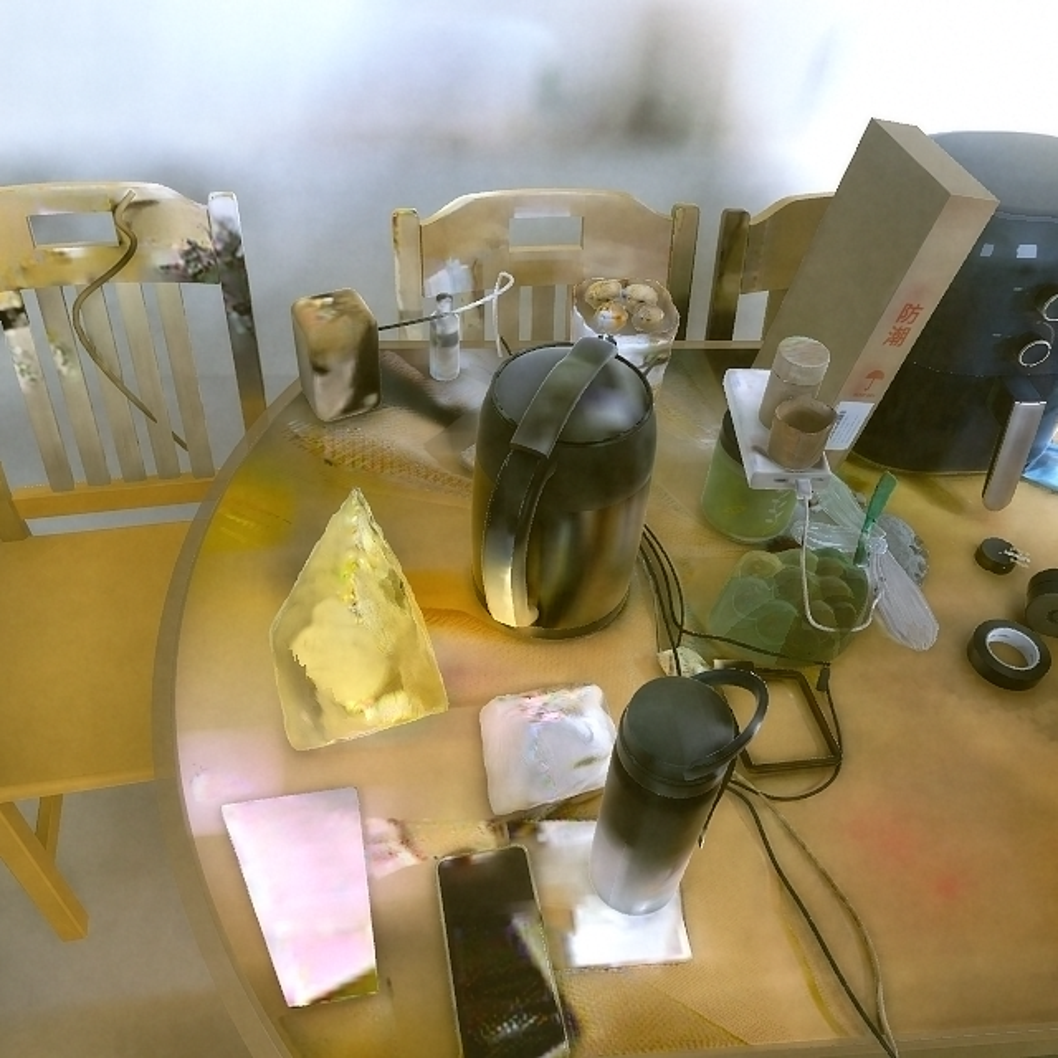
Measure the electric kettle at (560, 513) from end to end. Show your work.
Real span ≈ 26.8 cm
Endpoints: (551, 639), (574, 342)
Span in the image = √((574 - 551)² + (639 - 342)²) = 298 px
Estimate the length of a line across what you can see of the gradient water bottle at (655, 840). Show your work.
Real span ≈ 6.8 cm
Endpoints: (597, 818), (692, 854)
Span in the image = √((692 - 597)² + (854 - 818)²) = 102 px
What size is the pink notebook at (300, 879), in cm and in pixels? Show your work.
Real span ≈ 15.9 cm
Endpoints: (288, 795), (318, 1005)
Span in the image = √((318 - 288)² + (1005 - 795)²) = 212 px
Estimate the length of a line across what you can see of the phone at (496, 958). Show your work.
Real span ≈ 7.2 cm
Endpoints: (448, 967), (548, 949)
Span in the image = √((548 - 448)² + (967 - 949)²) = 102 px
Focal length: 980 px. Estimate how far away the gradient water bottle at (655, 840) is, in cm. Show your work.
Distance from the camera = focal length × real span / span in the image = 980 × 6.8 / 102 = 65.3 cm
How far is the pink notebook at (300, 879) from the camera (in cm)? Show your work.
Distance from the camera = focal length × real span / span in the image = 980 × 15.9 / 212 = 73.5 cm
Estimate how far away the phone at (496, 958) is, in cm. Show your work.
Distance from the camera = focal length × real span / span in the image = 980 × 7.2 / 102 = 69.2 cm
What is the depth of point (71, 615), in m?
1.257
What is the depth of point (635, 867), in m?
0.662
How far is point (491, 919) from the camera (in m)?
0.706
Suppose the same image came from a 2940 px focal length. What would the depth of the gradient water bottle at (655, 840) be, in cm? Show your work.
Distance from the camera = focal length × real span / span in the image = 2940 × 6.8 / 102 = 196.0 cm
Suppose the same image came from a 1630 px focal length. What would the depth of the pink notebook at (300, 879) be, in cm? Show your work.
Distance from the camera = focal length × real span / span in the image = 1630 × 15.9 / 212 = 122.2 cm
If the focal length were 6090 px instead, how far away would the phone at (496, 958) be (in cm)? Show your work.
Distance from the camera = focal length × real span / span in the image = 6090 × 7.2 / 102 = 429.9 cm
